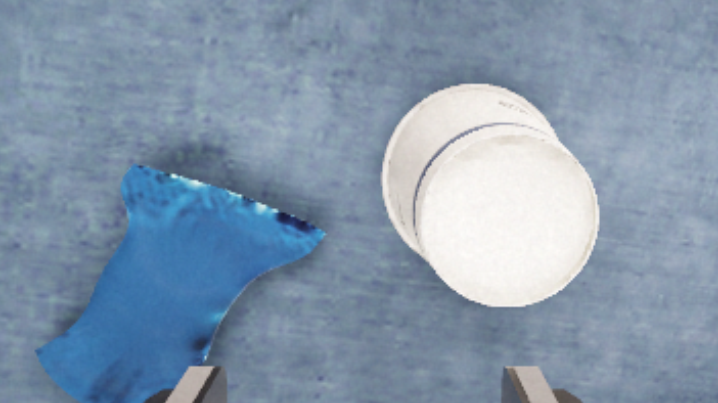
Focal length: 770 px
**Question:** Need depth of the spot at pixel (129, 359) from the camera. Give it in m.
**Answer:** The depth is 0.311 meters.

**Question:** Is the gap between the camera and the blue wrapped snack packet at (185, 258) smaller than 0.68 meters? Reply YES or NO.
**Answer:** YES.

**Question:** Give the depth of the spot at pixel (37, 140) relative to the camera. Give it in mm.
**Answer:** About 312 millimeters from the camera.

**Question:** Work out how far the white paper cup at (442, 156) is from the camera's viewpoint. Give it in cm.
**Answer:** The white paper cup at (442, 156) sits about 22.9 centimeters away.

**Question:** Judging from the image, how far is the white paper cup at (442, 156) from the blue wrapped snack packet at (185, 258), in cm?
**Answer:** It comes to 11.8 centimeters.

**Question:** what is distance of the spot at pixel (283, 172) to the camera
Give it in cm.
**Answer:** The depth is 31.2 centimeters.

